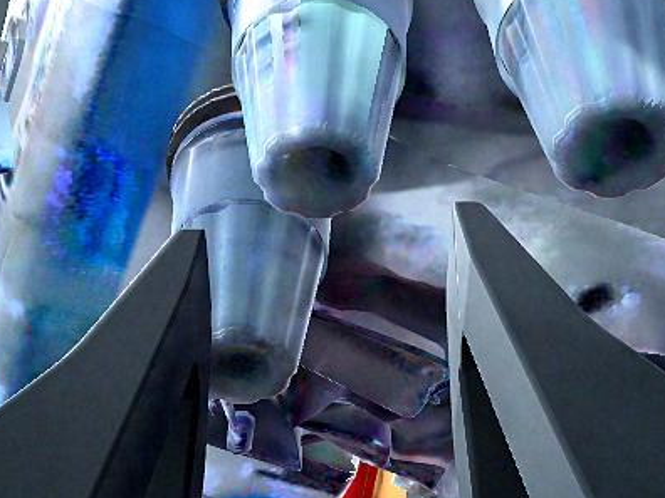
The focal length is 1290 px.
I need to know which is nearer the camera, the surface at (x=146, y=24) or the overlock machine tension knob at (x=333, y=108).
Answer: In the comparison between the surface at (x=146, y=24) and the overlock machine tension knob at (x=333, y=108), the closer to the camera is the overlock machine tension knob at (x=333, y=108).
Give me the depth of the surface at (x=496, y=161). Measure in mm.
Answer: As far as I can tell, the surface at (x=496, y=161) is 194 mm from the camera.
Where along the depth axis is the surface at (x=467, y=485), counting from the camera? Measure in mm.
Answer: The z-distance from the camera to the surface at (x=467, y=485) is 128 mm.
Give me the depth of the surface at (x=595, y=101). Measure in mm.
Answer: From the lens, the surface at (x=595, y=101) is about 136 mm away.
I'm trying to tell which is farther from the camera, the surface at (x=215, y=448) or the surface at (x=165, y=262).
Answer: From the camera's viewpoint, the farther of the surface at (x=215, y=448) and the surface at (x=165, y=262) is the surface at (x=215, y=448).
quick q: the surface at (x=449, y=488) under 500 mm from the cam? Yes or no?
Answer: yes
